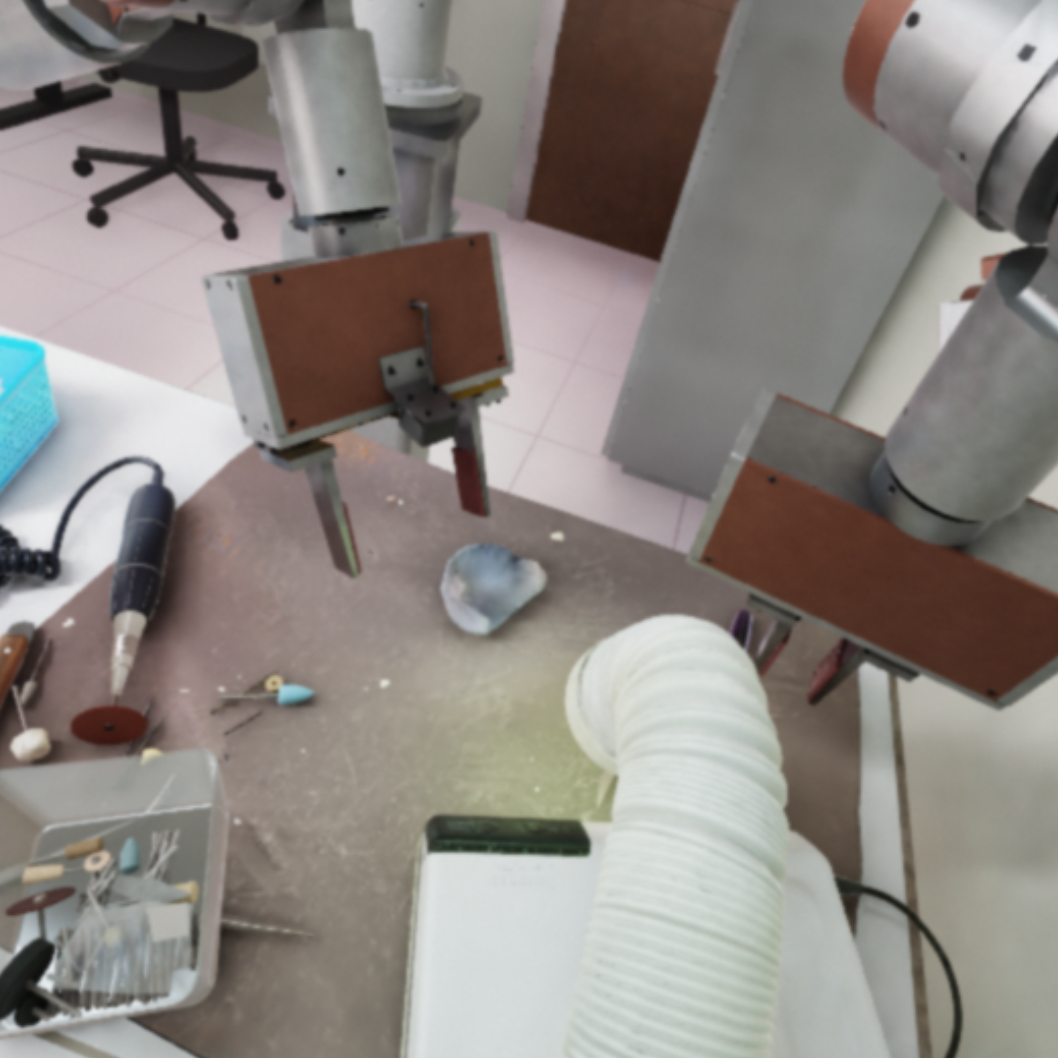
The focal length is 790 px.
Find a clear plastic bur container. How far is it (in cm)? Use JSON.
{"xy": [100, 806], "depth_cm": 36.8}
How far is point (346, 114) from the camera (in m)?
0.370
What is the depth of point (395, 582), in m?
0.538
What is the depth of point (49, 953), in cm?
32.9
